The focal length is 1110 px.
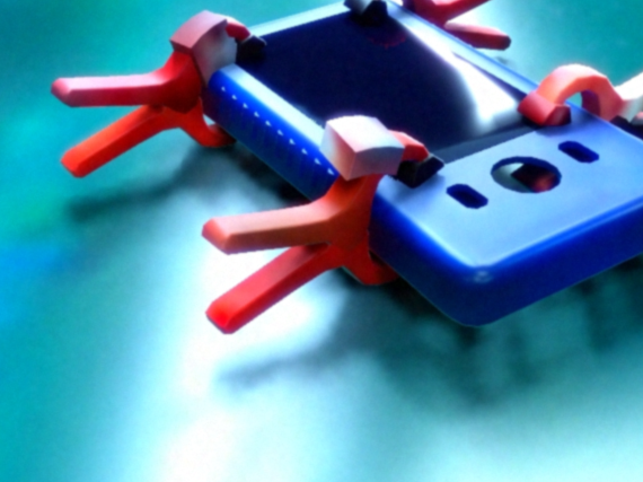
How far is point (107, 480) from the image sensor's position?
0.327 m

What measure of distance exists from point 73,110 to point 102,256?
12.0cm

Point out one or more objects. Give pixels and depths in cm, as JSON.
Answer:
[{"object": "red clamp", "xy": [318, 236], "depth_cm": 36.6}]

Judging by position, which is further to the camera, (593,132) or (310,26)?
(310,26)

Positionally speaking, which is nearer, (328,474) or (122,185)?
(328,474)

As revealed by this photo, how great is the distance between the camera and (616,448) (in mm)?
338

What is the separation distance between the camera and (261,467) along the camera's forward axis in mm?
331

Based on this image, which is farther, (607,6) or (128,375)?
(607,6)

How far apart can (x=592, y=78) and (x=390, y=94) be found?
0.077 m

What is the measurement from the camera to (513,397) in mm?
356

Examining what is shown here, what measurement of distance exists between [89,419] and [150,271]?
0.078 metres

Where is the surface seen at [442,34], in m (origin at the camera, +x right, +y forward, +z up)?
(0.053, 0.484, 0.090)

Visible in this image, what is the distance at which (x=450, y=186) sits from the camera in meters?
0.385

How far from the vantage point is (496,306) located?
0.354 meters

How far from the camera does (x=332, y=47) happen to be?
473 millimetres

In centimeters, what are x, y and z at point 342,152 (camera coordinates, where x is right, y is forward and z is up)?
(0.7, 36.6, 2.9)

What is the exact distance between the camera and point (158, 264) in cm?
41.5

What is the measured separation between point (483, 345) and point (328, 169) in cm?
8.3
